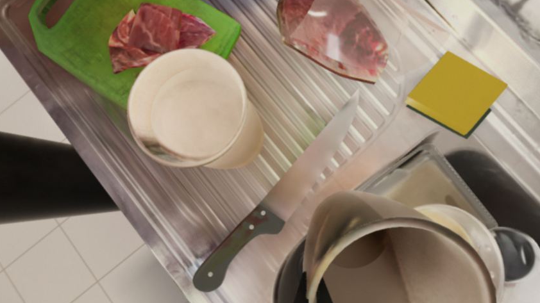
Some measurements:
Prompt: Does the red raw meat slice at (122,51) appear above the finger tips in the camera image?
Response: Yes.

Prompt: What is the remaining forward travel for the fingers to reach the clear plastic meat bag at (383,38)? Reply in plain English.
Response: Around 0.280 m to go.

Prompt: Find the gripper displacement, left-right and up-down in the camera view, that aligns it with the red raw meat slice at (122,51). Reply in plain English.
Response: 0.262 m left and 0.069 m up, then it's aligned.

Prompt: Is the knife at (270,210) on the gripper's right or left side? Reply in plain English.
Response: Left, judging by the image.

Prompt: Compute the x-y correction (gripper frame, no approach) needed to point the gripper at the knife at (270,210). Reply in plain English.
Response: To center the knife at (270,210) on the tool axis, the gripper moves 0.049 m left and 0.117 m down.

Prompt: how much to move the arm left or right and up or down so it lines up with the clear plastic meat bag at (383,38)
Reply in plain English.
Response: Needs 0.096 m right and 0.087 m up to point at the clear plastic meat bag at (383,38).

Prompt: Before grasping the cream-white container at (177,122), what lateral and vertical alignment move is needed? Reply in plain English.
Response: 0.129 m left and 0.015 m up in the gripper frame.

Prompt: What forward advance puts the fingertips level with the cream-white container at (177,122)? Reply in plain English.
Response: 0.165 m forward.

